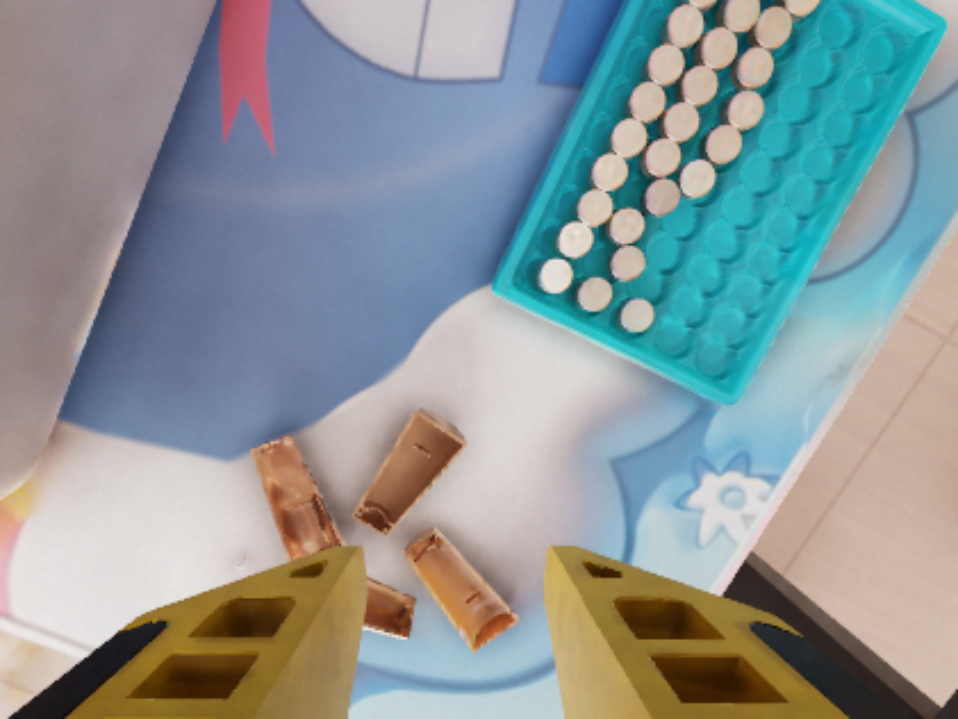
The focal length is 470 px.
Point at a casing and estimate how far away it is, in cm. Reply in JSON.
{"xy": [428, 442], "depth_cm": 17.3}
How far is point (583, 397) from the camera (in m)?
0.173
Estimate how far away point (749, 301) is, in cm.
16.3
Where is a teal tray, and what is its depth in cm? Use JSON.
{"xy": [870, 53], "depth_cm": 14.9}
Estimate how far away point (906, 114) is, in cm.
15.8
